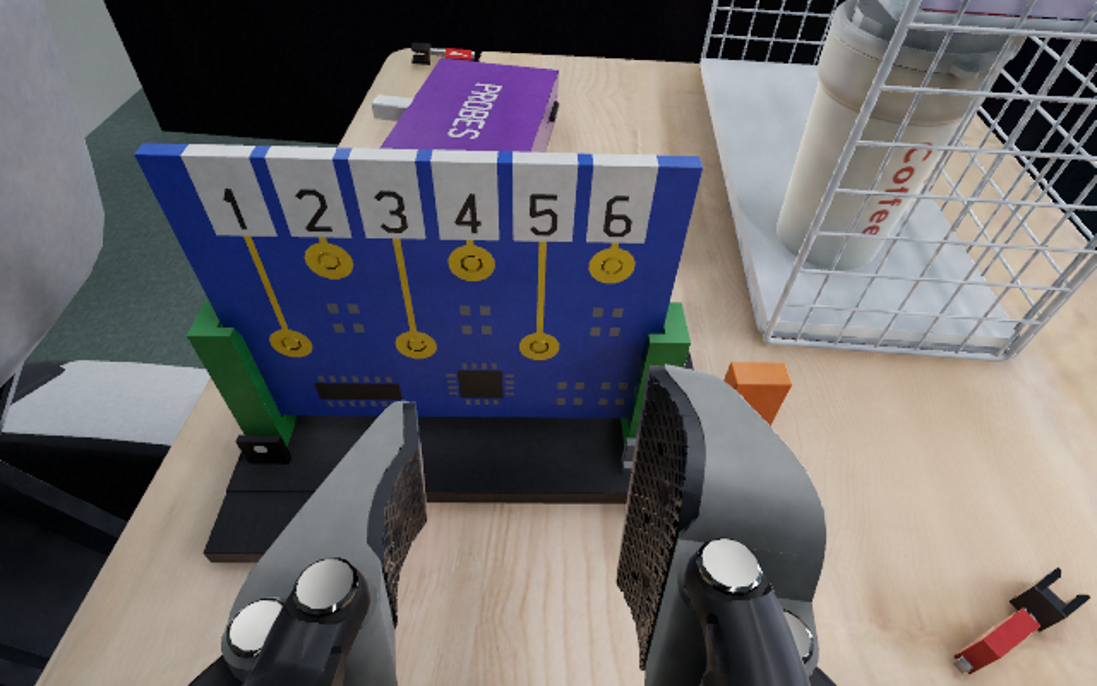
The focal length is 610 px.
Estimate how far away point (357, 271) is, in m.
0.227
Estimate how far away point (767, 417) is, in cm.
29.3
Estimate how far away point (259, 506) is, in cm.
28.5
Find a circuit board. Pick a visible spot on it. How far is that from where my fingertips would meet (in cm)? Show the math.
Where the fingertips would meet: pixel (529, 413), depth ≈ 13.1 cm
Circuit board: pixel (314, 309), depth ≈ 24.1 cm
Ahead = object depth − fingertip depth = 24.1 − 13.1 = 11.0 cm
Right of the fingertips ≈ -8.8 cm
Down from the fingertips ≈ -2.8 cm
Total distance = √(ahead² + right² + down²) = √(11.0² + (-8.8)² + (-2.8)²) = 14.4 cm
